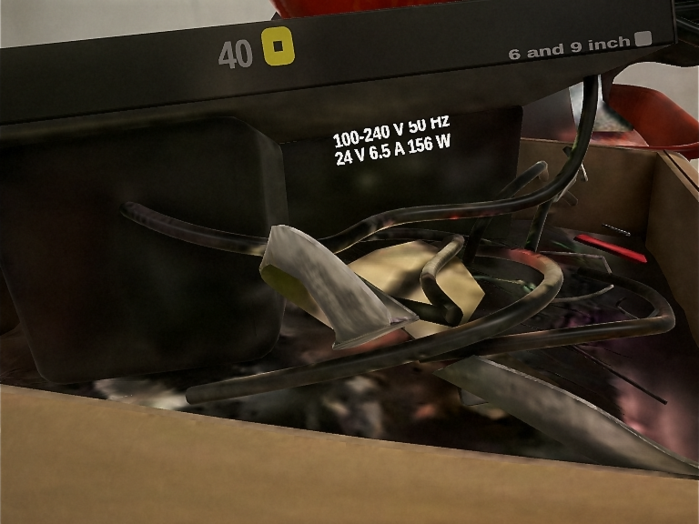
Estimate the camera's range to the grey curved strip at 516,387. Answer in inches. Use a full sentence.
Along the camera's viewing axis, the grey curved strip at 516,387 is 6.0 inches out.

Is the spot at pixel 565,357 or is the spot at pixel 338,75 the farther one from the camera? Use a full sentence.
Between the spot at pixel 565,357 and the spot at pixel 338,75, the one lying at greater depth is the spot at pixel 565,357.

Camera distance of the spot at pixel 288,349? Answer in inches. Use a full sentence.
Measured from the camera, the spot at pixel 288,349 is 9.7 inches away.

From the camera's point of view, which is nearer: the spot at pixel 624,251 or the spot at pixel 184,254? Use a full sentence.
Of the spot at pixel 184,254 and the spot at pixel 624,251, the one nearer the lens is the spot at pixel 184,254.

I'd like to know which is nearer the camera: the spot at pixel 71,52 or the spot at pixel 637,475. Use a full sentence.
Between the spot at pixel 71,52 and the spot at pixel 637,475, the one that comes first in depth is the spot at pixel 637,475.

distance from the spot at pixel 288,349 to the grey curved strip at 516,387? Answer in inches. Use a full sentence.
Measured point to point, the spot at pixel 288,349 and the grey curved strip at 516,387 are 4.6 inches apart.

